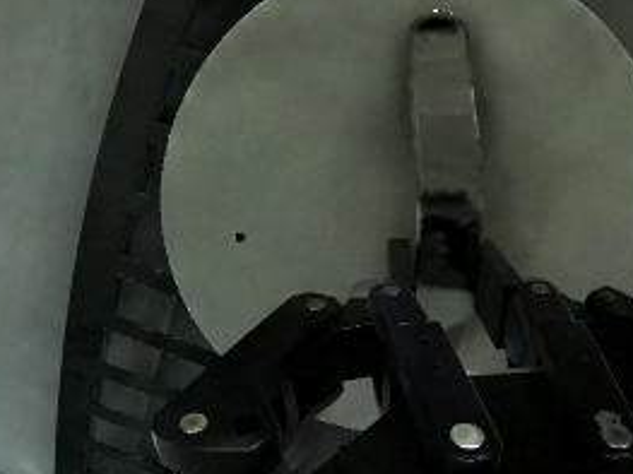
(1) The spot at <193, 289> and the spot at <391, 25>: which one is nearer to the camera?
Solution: the spot at <391, 25>
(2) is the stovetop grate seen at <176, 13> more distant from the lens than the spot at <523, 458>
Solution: yes
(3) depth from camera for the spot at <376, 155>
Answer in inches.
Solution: 6.8 inches
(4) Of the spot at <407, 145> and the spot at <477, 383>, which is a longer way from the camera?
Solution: the spot at <407, 145>
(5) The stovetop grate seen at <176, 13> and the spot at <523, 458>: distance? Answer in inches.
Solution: 8.0 inches
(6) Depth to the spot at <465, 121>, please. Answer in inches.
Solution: 6.0 inches
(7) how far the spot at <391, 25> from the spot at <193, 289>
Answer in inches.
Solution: 4.8 inches
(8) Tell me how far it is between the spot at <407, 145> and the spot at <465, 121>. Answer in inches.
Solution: 1.0 inches
